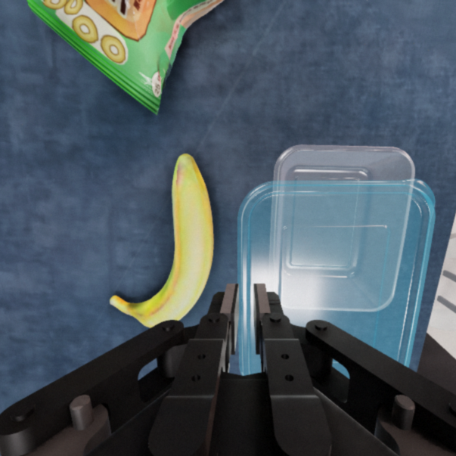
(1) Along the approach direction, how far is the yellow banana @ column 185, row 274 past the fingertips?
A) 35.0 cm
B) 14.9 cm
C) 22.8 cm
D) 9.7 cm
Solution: D
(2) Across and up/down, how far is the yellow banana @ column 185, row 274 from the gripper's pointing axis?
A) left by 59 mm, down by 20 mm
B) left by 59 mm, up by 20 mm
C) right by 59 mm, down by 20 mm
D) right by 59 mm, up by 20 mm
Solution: A
